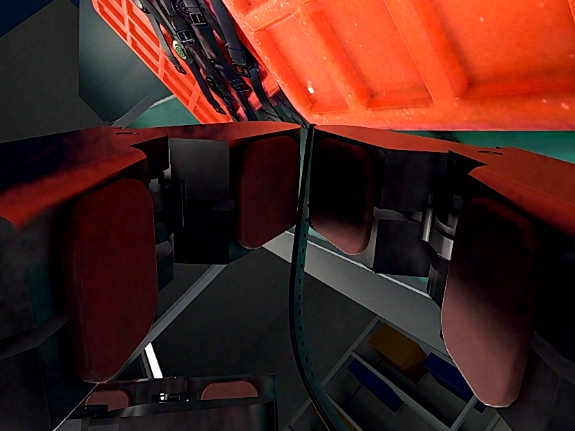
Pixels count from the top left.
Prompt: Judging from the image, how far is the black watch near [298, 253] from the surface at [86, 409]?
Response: ~0.081 metres.

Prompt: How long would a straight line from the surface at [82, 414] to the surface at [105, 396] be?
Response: ~0.119 metres.

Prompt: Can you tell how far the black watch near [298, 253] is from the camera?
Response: ~0.137 metres.

